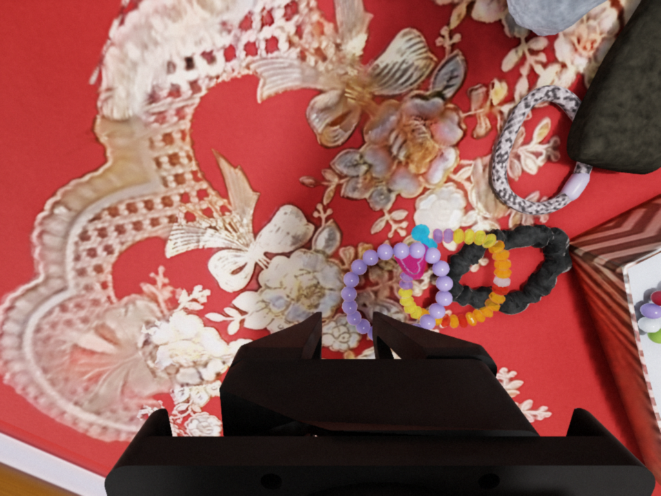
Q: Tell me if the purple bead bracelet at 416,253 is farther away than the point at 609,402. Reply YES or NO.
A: NO.
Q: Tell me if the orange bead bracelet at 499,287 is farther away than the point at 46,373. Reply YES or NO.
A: NO.
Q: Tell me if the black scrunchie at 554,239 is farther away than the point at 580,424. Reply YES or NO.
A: YES.
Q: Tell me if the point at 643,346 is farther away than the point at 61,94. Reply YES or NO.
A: YES.
